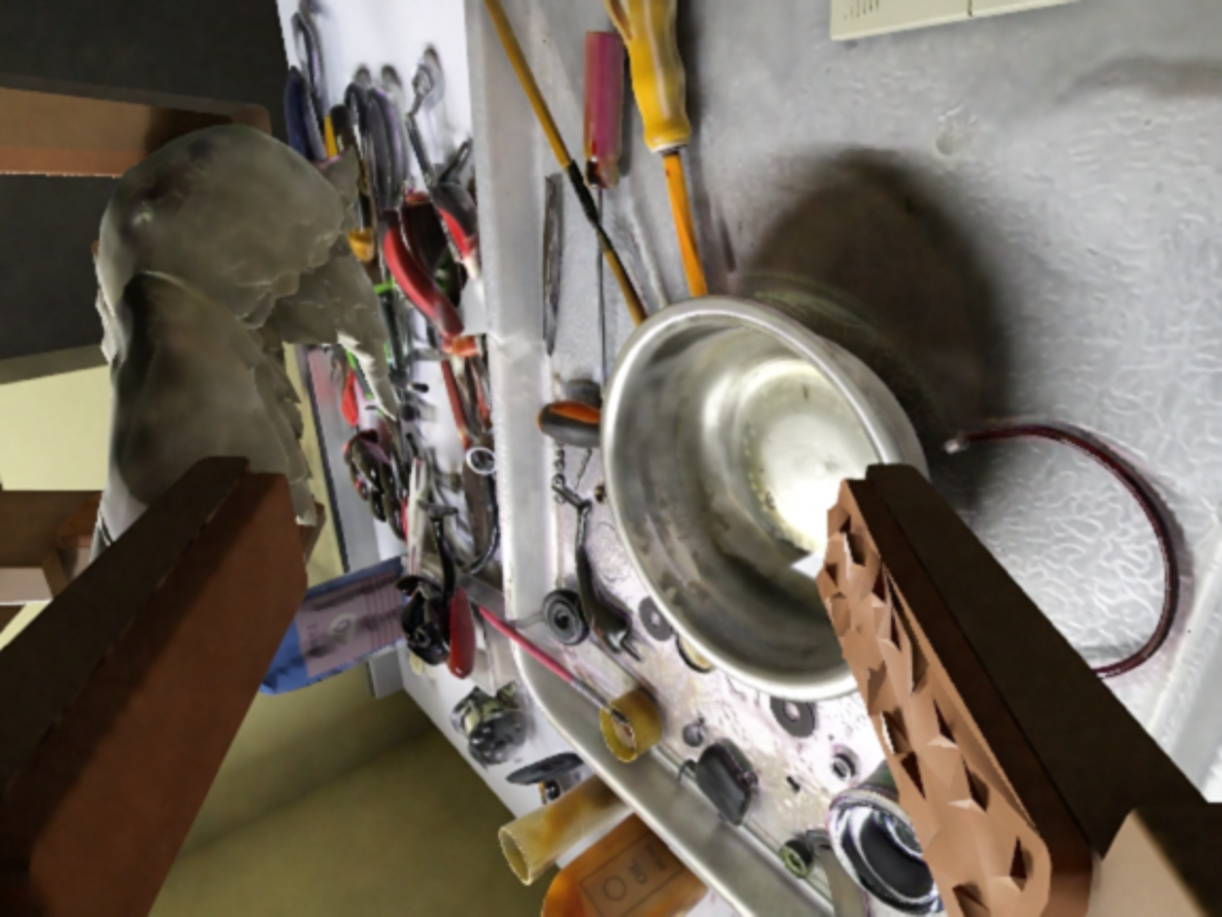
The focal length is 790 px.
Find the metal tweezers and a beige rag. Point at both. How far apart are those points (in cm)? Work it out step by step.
Metal tweezers: pixel (554, 234), depth ≈ 37.5 cm
Beige rag: pixel (247, 206), depth ≈ 8.8 cm
Gap across the image ≈ 8.1 cm
Depth gap = 37.5 − 8.8 = 28.7 cm
Distance = √(gap across the image² + depth gap²) = √(8.1² + 28.7²) = 29.8 cm
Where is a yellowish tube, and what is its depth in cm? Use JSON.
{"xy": [531, 858], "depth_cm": 43.5}
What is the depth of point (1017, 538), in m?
0.24
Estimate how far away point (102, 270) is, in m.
0.09
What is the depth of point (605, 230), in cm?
35.2
